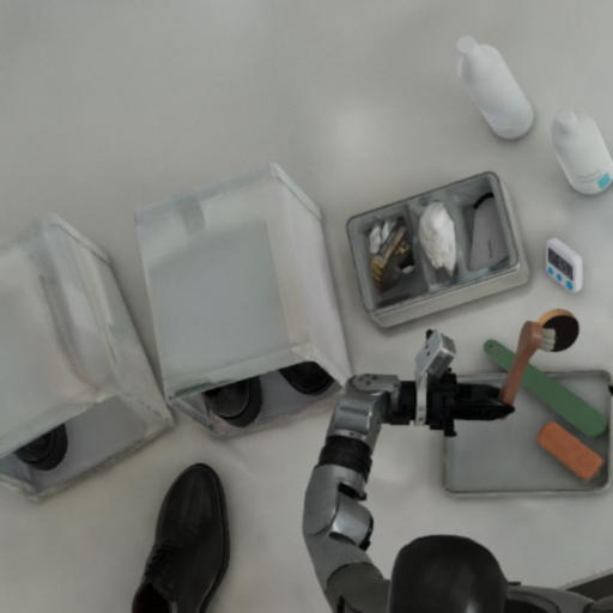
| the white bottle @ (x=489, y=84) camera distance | 2.36m. |
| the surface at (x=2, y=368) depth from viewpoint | 2.47m. |
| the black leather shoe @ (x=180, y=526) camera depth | 2.43m. |
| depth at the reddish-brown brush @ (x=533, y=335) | 2.20m. |
